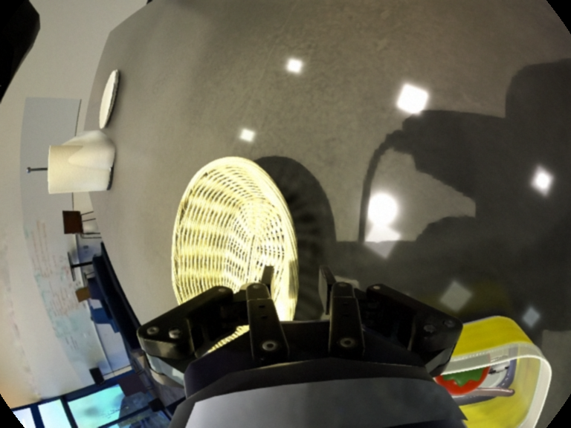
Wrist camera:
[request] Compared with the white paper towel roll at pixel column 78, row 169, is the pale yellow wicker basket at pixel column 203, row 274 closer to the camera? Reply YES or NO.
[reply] YES
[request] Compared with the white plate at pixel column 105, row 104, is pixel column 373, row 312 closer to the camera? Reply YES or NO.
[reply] YES
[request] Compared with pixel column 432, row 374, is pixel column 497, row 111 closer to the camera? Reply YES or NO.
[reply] NO
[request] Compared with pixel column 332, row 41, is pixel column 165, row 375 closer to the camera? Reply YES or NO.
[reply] YES
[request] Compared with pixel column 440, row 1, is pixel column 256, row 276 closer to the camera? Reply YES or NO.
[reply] NO
